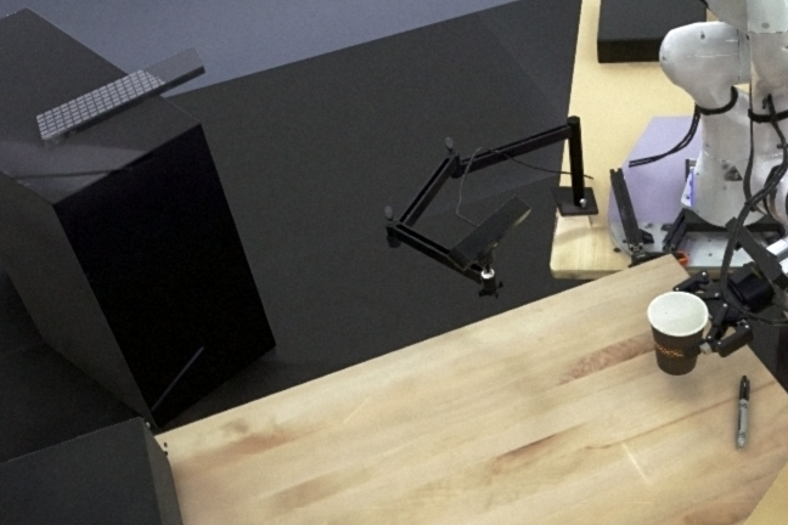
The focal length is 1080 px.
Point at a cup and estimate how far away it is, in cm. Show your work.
Location: (676, 331)
Edge pixels: (673, 291), (689, 371)
Apparent size = √((689 − 673)² + (371 − 291)²) = 82 px
Physical size ≈ 12.5 cm
Depth = focal length × physical size / apparent size = 1080 × 12.5 / 82 = 164.6 cm
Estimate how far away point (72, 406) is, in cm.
294.8
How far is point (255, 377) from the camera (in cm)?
297.2
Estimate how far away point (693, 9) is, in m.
2.614
